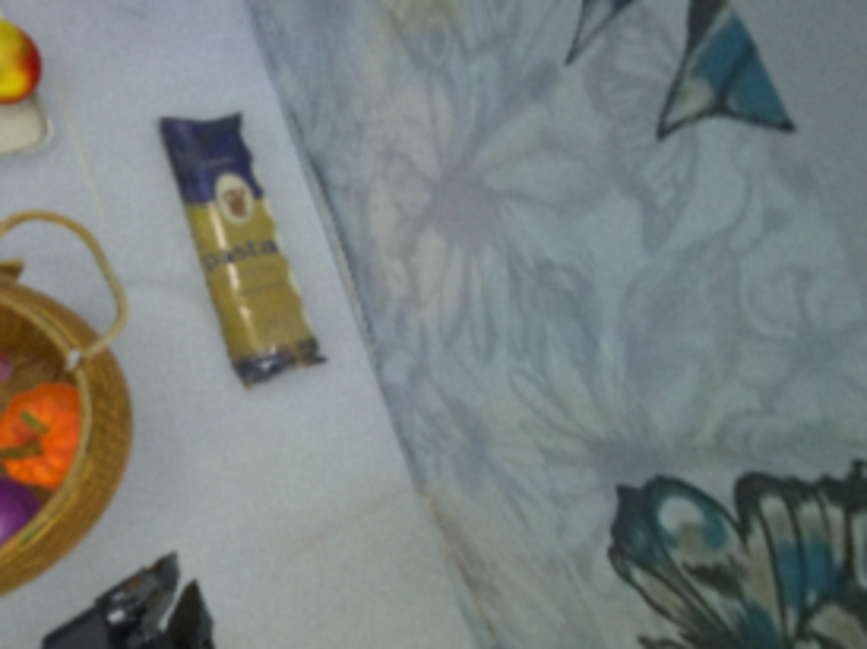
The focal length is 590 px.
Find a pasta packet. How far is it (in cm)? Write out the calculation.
Position in the image: (270, 340)
Opposite edges: (196, 120), (284, 376)
Apparent span = √((284 - 196)² + (376 - 120)²) = 271 px
Actual span ≈ 28.1 cm
Distance from the camera = focal length · actual span / apparent span = 590 · 28.1 / 271 = 61.2 cm
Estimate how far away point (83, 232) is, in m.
0.454
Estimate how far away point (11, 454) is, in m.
0.433
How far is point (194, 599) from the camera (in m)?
0.314
